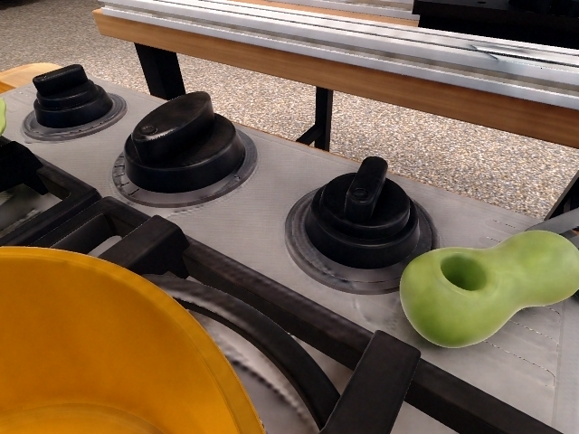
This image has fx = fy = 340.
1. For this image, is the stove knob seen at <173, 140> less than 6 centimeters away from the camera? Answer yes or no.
No
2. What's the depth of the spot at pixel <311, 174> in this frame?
13.6 centimeters
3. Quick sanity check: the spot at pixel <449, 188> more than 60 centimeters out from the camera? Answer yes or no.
Yes
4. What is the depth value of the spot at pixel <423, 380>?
6.9 centimeters
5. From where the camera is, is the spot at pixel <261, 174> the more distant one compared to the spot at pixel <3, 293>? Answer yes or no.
Yes
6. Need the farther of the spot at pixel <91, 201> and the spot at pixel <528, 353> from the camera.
The spot at pixel <91, 201>
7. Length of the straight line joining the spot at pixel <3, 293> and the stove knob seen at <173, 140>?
8.6 centimeters
